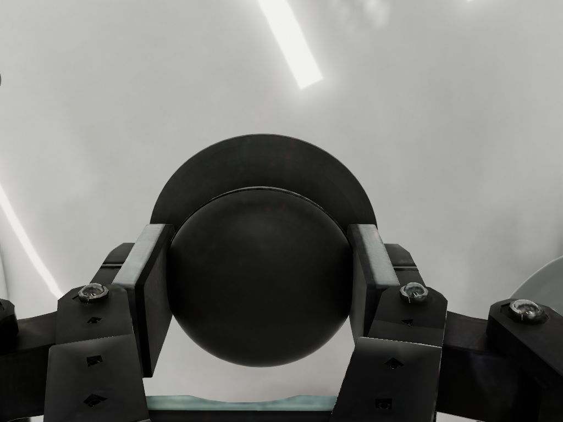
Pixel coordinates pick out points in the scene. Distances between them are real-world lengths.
If I drew a straight line from pixel (x=145, y=243) to pixel (x=305, y=206), how long would it be?
about 1.5in
If I drew a straight line from pixel (x=514, y=348) to pixel (x=147, y=343), how long would it be?
about 2.7in
If I drew a straight line from pixel (x=230, y=196) to pixel (x=77, y=377), how long would it be?
about 2.5in
